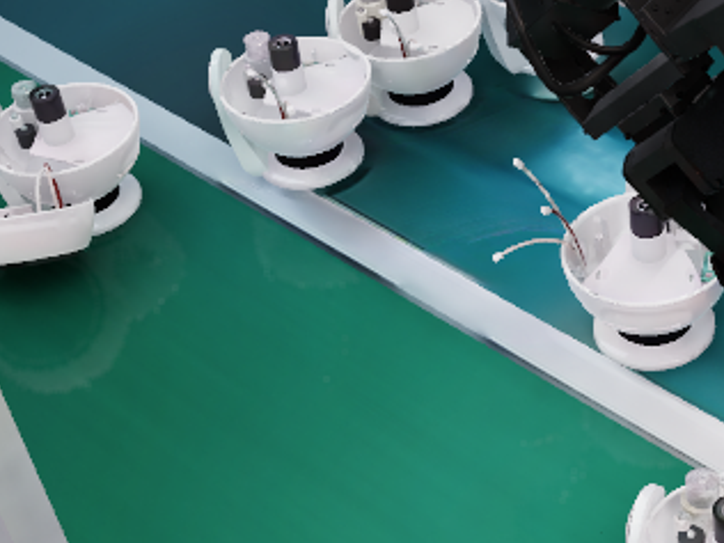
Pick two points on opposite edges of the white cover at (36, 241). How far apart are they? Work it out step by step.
True size ~ 4.2 cm
Endpoints: (33, 208), (39, 262)
Size in the image = sqrt((39 - 33)**2 + (262 - 208)**2) = 54 px
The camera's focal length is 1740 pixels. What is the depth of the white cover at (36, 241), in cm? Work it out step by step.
Depth = focal length * true size / size in the image = 1740 * 4.2 / 54 = 135.3 cm
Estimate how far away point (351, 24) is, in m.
1.462
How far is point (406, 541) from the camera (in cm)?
112.8
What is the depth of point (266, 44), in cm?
138.4
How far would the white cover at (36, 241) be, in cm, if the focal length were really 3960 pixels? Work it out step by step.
Depth = focal length * true size / size in the image = 3960 * 4.2 / 54 = 308.0 cm
